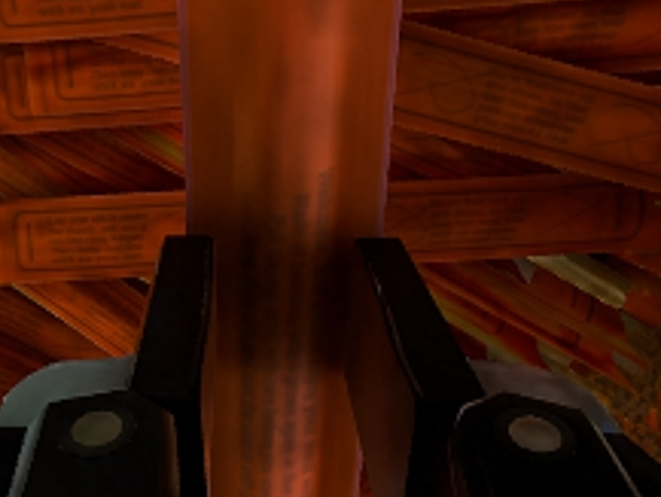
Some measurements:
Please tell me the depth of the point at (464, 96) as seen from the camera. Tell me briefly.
Roughly 19.8 cm.
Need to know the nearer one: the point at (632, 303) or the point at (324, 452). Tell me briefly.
The point at (324, 452) is closer to the camera.
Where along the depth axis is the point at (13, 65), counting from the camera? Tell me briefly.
19.3 cm or so.
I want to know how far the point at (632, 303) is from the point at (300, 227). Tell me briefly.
Close to 20.1 cm.
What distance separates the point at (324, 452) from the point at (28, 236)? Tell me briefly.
It comes to 13.3 cm.
